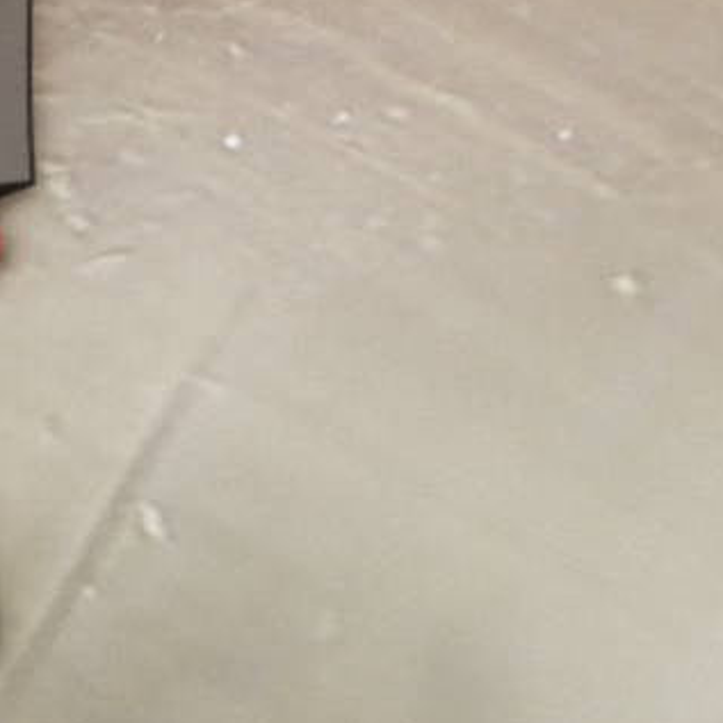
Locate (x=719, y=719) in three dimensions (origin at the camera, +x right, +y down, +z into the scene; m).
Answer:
(0.080, 0.080, 0.144)

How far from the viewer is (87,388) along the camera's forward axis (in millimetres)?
172

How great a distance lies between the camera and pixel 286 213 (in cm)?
17.4

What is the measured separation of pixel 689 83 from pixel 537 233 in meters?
0.06

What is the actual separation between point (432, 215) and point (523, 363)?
0.129 feet

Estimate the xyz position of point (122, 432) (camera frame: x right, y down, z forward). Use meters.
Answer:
(-0.055, 0.015, 0.169)

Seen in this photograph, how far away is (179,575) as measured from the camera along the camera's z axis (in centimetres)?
16.2

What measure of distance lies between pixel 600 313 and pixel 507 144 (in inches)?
1.79

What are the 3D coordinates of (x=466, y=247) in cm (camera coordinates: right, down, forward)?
(2.3, -2.6, 16.8)

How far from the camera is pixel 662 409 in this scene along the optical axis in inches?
6.20

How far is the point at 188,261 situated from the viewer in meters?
0.17

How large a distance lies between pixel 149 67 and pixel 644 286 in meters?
0.14

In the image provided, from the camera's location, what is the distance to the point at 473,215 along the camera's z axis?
16.9cm

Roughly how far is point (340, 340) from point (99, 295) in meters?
0.06

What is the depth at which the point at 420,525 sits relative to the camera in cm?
15.9

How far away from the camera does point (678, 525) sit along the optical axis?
0.502ft

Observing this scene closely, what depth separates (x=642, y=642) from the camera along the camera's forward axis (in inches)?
5.88

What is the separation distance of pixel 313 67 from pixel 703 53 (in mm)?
99
